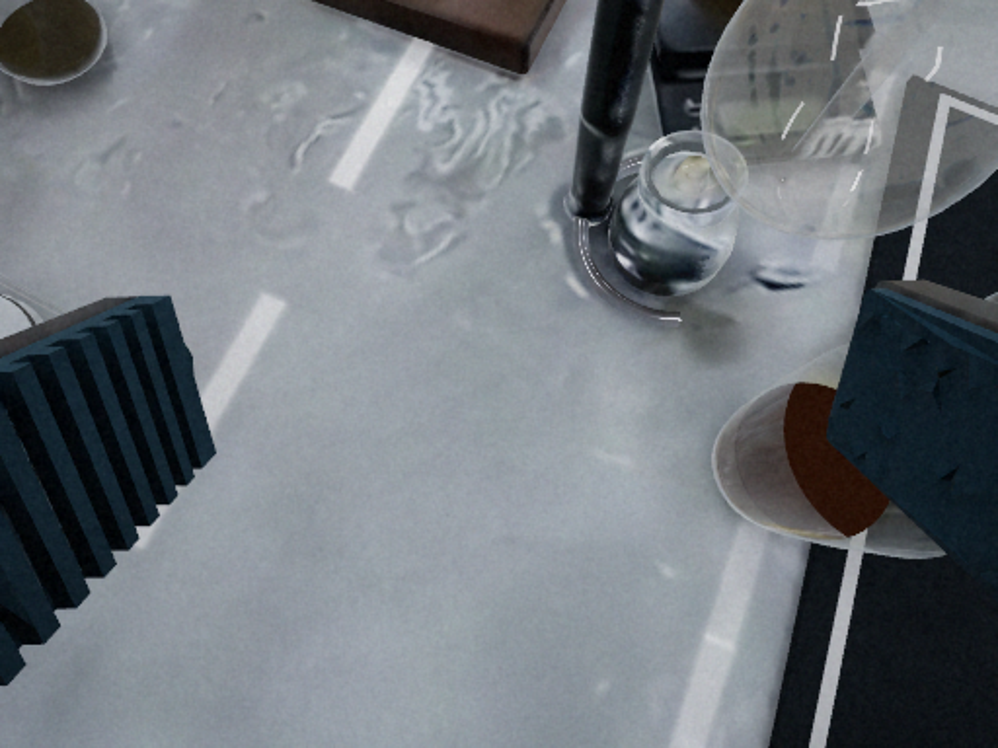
How much approach distance remains between the fingertips and the spot at pixel (979, 725), in centimeters? Number only. Answer: 8.3
How much approach distance remains between the fingertips and the spot at pixel (609, 73), in centimeters? Number only. Answer: 16.8
How much approach distance remains between the fingertips and the spot at pixel (464, 51), in centimeters? Number only. Answer: 32.6
